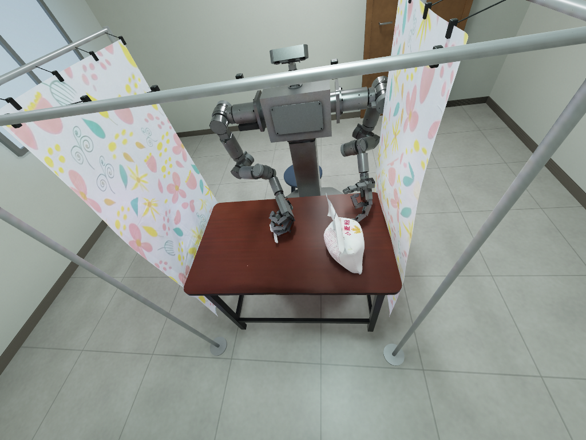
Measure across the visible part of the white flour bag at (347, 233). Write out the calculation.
True size: about 16.8 cm
Edges: (324, 232), (363, 234)
Size in pixels = sqrt((363 - 324)^2 + (234 - 232)^2) = 39 px
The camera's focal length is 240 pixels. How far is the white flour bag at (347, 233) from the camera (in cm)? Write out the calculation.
Distance = focal length * true size / size in pixels = 240 * 16.8 / 39 = 103.4 cm
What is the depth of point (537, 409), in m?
1.233
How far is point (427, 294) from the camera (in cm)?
168.0
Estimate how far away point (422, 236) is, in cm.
197.6
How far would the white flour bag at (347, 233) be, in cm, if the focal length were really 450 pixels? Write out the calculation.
Distance = focal length * true size / size in pixels = 450 * 16.8 / 39 = 193.8 cm
